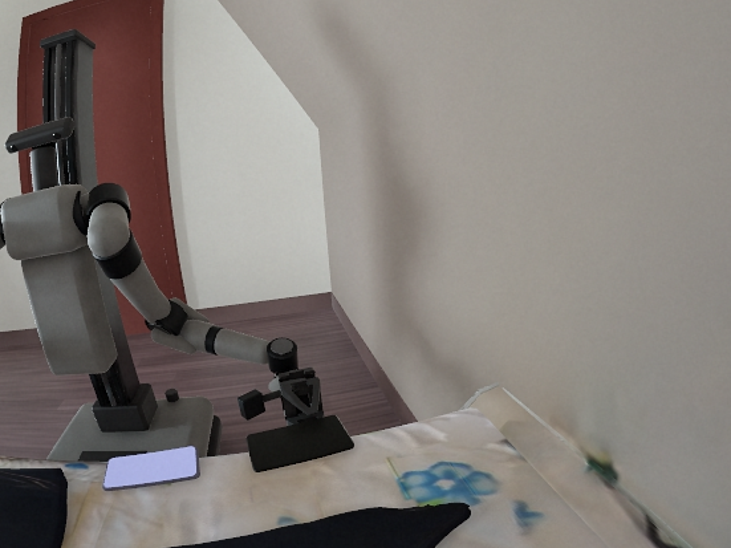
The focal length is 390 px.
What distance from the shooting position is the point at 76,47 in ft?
1.997

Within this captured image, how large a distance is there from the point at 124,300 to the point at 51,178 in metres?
1.576

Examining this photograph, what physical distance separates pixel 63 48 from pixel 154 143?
126.3 cm

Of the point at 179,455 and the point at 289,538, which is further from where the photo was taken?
the point at 179,455

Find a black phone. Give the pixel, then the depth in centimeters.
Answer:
[297,442], 52.0 centimeters

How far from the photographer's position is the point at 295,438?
53.0cm

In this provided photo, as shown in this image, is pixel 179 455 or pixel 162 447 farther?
pixel 162 447

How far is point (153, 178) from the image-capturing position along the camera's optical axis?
183.3cm

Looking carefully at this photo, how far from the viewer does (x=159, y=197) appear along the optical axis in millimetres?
1854

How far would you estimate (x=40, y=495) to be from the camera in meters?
0.341

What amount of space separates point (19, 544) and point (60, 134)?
71.6 cm

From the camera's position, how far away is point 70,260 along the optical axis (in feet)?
2.032

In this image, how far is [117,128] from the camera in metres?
1.704

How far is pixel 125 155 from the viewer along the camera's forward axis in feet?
5.763

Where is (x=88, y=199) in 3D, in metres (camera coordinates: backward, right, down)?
(-0.615, -0.547, -0.145)

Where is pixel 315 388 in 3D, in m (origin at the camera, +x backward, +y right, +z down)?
(-0.611, -0.082, 0.188)

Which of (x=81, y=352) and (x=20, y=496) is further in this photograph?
(x=81, y=352)

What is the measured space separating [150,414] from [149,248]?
1.299 m
